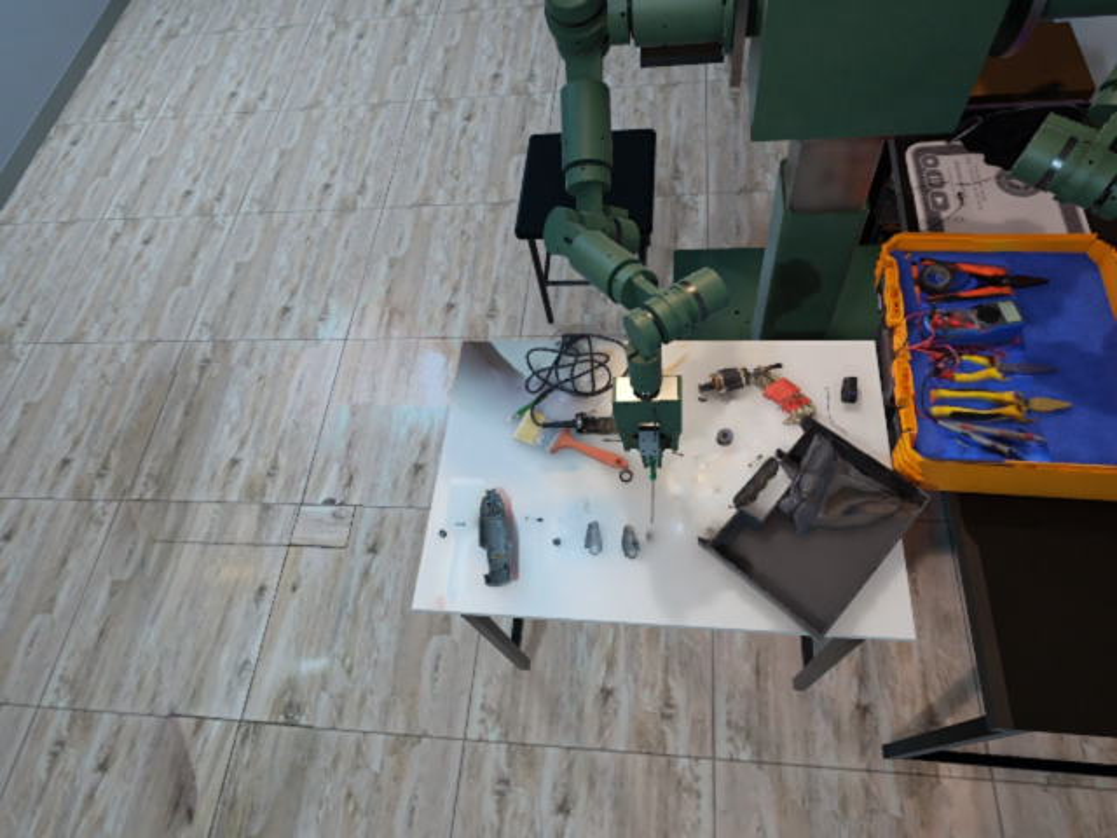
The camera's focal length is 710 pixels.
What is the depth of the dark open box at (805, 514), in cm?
101.5
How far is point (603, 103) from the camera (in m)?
1.059
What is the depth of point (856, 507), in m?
1.085
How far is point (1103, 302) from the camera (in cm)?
117.4
